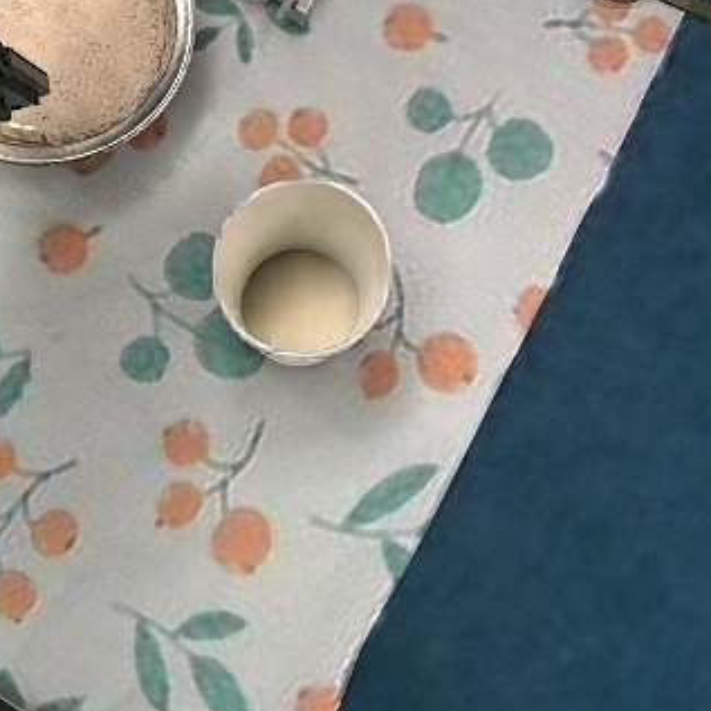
Question: For the log: distance between the paper cup at (x=301, y=238) and the point at (x=416, y=510) in mm? Digits only.
Answer: 131

Question: Depth of the paper cup at (x=301, y=238) from the viewer in mm? Digits only.
Answer: 566

Question: Find the distance between the point at (x=324, y=108) and the camera. (Unit: mm) Digits only.
Answer: 602

Question: What's the distance from my viewpoint to the point at (x=543, y=59) in mm? Digits only.
Answer: 610

Question: distance from camera to the point at (x=451, y=164) in mm? Digits only.
Answer: 600

